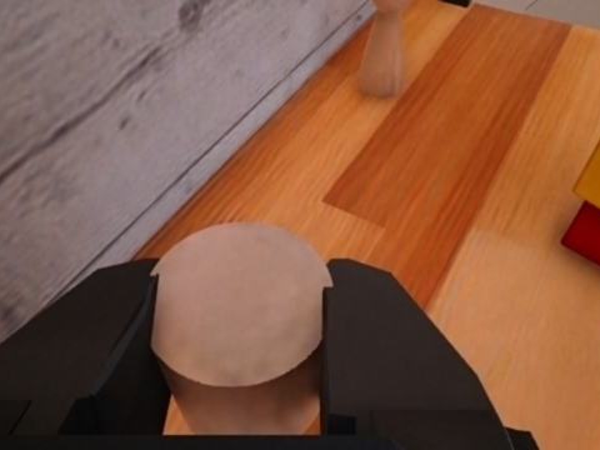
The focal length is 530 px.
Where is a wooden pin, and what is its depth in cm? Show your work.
Pixel: (383, 84)
Endpoints: (366, 46), (403, 49)
Span in the image = √((403 - 366)² + (49 - 46)²) = 37 px
Physical span ≈ 1.8 cm
Depth = focal length · physical span / span in the image = 530 · 1.8 / 37 = 25.8 cm
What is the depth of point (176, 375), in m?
0.072
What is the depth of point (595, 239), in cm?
19.7
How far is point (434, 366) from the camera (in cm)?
6.1
